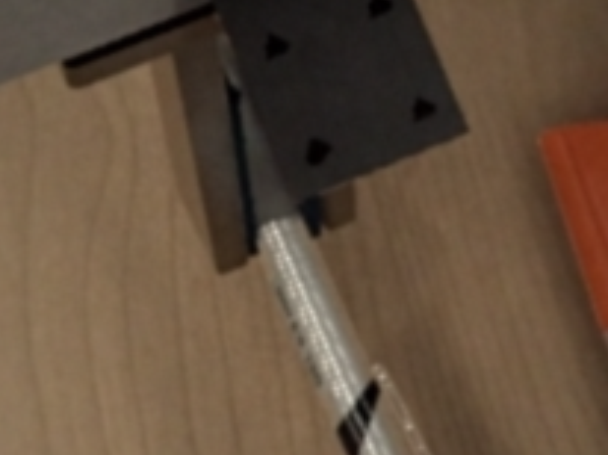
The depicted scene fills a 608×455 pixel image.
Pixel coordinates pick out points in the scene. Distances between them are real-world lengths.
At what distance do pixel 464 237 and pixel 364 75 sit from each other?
177 mm

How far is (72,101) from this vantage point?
2.158 ft

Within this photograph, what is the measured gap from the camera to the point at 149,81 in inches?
25.91

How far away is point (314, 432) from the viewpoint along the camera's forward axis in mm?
640

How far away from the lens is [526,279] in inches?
25.45

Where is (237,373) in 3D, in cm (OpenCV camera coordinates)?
(-1.3, 2.8, 64.4)

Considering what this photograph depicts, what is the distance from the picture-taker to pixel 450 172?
0.652m

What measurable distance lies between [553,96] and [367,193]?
0.135 ft

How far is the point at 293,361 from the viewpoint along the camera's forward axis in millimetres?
644

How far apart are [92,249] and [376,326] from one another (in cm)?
5.7

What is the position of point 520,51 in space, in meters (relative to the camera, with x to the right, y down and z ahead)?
(0.042, -0.034, 0.657)

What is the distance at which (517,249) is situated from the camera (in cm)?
64.8

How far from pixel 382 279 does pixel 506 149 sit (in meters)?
0.035

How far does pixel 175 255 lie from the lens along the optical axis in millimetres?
650
